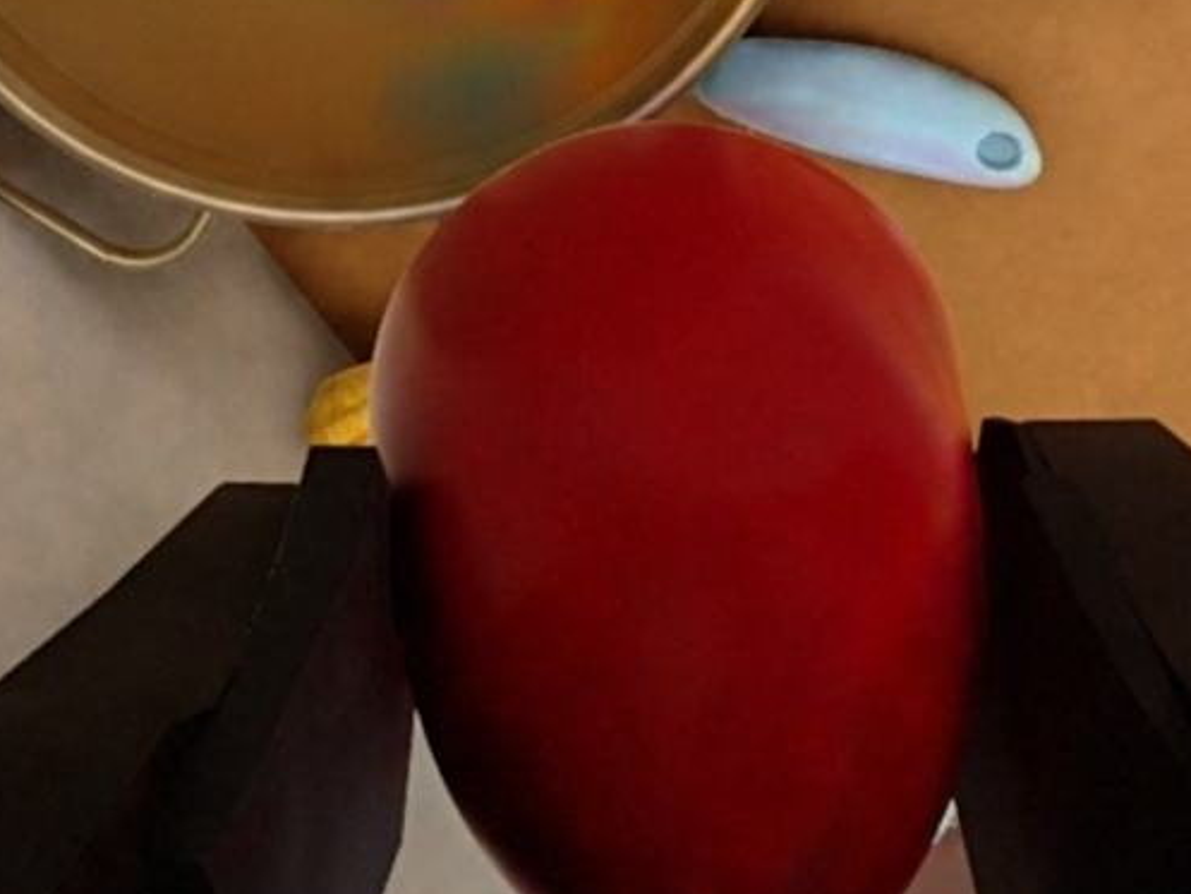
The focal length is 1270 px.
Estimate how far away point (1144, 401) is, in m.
0.18
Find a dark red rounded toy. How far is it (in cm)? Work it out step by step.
Position in the image: (655, 319)
Endpoints: (390, 591), (982, 516)
Size in pixels = √((982 − 390)² + (591 − 516)²) = 597 px
Physical size ≈ 3.2 cm
Depth = focal length × physical size ÷ size in pixels = 1270 × 3.2 ÷ 597 = 6.8 cm
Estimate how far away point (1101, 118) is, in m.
0.16
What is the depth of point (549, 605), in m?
0.06
